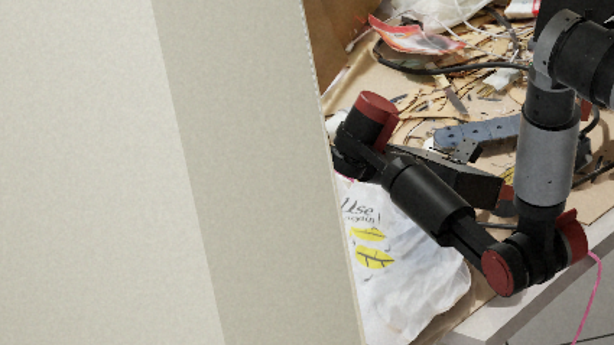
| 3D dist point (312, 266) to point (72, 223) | 0.19 m |
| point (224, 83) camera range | 1.93 m |
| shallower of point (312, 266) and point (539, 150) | Point (312, 266) |
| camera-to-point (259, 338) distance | 2.04 m |
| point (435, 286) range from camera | 3.20 m |
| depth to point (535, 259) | 2.97 m |
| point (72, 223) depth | 2.06 m |
